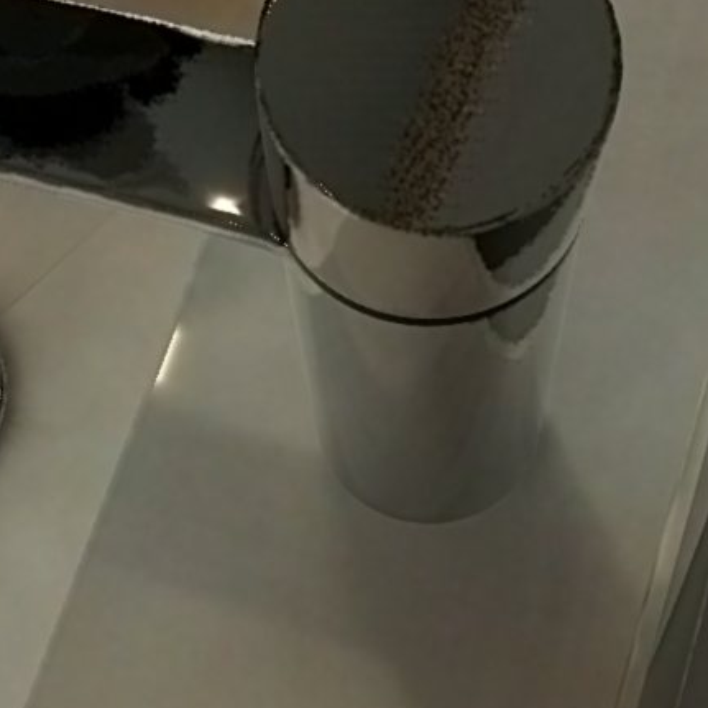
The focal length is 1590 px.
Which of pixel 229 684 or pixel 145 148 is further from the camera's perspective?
pixel 229 684

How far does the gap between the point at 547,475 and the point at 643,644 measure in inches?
1.67

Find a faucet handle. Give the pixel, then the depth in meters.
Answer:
(495, 63), 0.227 meters

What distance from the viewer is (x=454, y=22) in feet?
0.75

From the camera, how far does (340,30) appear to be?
0.23m

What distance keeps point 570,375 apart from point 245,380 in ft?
0.24

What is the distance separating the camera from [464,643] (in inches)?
13.51

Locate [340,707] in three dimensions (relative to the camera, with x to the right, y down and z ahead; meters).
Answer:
(-0.003, 0.076, 0.338)

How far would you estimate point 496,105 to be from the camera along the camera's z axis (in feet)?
0.74

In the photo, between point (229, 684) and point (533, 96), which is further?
point (229, 684)

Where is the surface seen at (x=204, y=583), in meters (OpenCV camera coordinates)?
(-0.033, 0.051, 0.349)

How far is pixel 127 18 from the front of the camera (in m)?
0.28

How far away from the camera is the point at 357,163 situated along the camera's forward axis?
223 mm

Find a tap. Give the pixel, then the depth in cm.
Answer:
(403,416), 29.0 cm

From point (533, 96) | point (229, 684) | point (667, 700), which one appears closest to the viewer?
point (533, 96)

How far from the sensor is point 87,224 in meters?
0.53

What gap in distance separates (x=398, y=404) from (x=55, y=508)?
0.753ft

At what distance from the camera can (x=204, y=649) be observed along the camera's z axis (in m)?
0.34

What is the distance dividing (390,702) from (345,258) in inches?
5.34
